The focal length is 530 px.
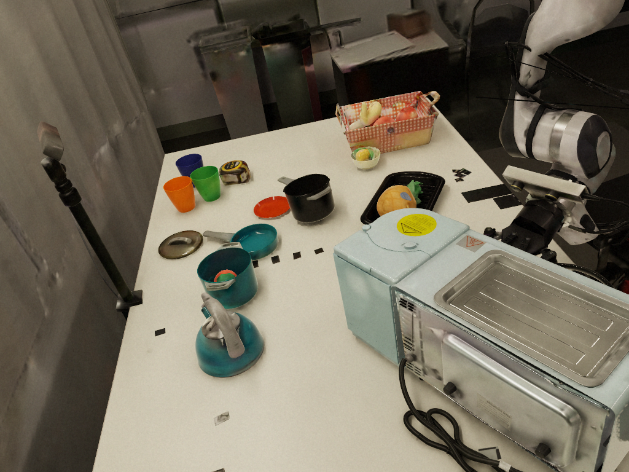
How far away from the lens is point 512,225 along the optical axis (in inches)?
36.99

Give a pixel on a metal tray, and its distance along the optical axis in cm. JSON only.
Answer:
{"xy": [529, 315], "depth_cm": 68.1}

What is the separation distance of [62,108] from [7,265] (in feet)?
2.352

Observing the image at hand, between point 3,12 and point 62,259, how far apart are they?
0.708 meters

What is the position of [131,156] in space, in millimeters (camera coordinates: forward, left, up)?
(2403, 838, 363)

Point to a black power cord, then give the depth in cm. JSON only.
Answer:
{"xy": [437, 430], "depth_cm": 75.9}

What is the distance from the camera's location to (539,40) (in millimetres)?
839

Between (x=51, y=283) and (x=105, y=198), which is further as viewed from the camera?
(x=105, y=198)

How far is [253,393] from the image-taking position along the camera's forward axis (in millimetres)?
903

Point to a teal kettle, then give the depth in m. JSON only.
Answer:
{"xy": [249, 341], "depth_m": 0.938}

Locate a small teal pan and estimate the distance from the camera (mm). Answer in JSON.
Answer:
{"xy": [260, 240], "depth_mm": 1262}

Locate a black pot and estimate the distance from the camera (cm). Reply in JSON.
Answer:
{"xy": [307, 195], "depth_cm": 122.1}

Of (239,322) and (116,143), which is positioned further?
(116,143)

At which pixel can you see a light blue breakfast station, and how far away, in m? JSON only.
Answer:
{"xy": [371, 283], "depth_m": 0.803}

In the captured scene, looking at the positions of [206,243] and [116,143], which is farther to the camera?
[116,143]

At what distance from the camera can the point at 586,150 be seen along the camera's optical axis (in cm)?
86.5

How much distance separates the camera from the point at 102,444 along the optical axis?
2.857 feet

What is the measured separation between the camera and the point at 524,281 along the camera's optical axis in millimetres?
733

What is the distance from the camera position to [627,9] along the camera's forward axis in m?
1.129

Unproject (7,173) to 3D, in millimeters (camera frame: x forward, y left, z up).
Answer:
(1326, 774, 157)

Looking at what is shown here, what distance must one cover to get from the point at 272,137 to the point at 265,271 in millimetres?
692

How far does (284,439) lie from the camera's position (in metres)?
0.820

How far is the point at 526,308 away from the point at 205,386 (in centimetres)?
55.6
